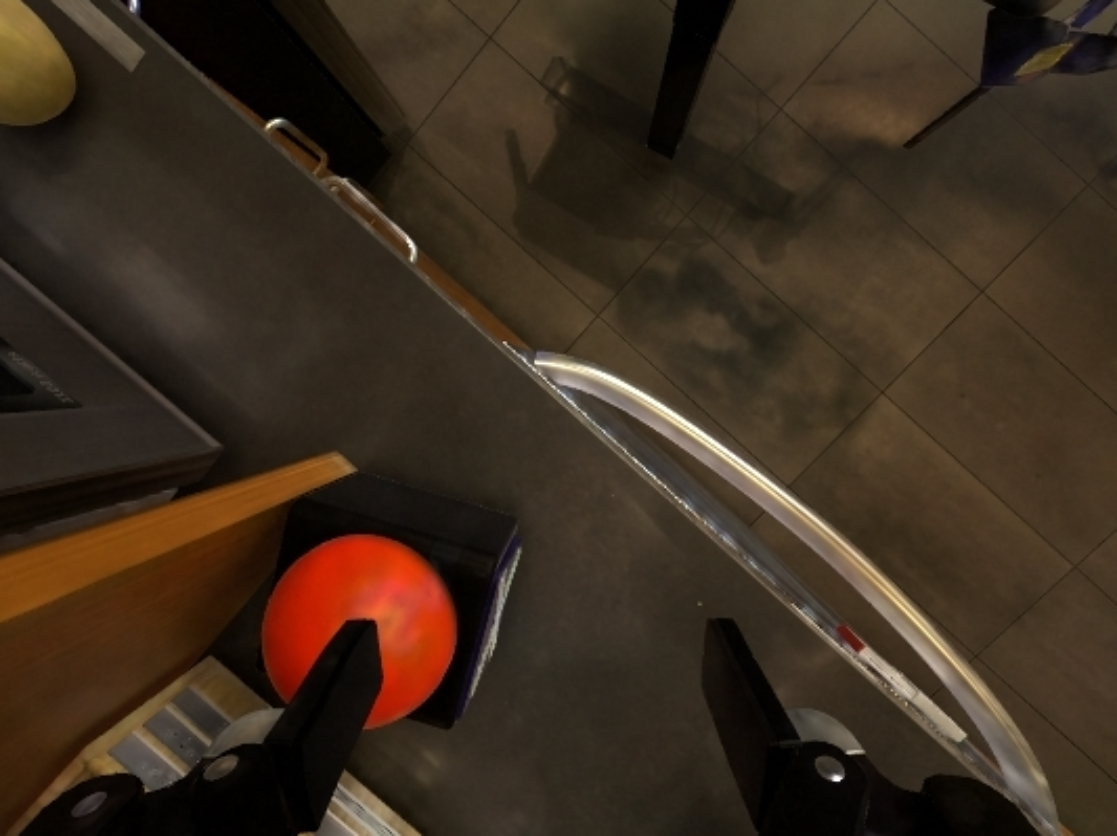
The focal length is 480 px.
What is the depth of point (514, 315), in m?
1.145
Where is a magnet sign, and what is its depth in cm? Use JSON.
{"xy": [841, 631], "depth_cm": 37.3}
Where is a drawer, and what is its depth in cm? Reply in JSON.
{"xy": [380, 218], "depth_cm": 39.2}
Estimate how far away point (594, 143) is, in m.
1.097
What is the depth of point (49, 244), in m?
0.311
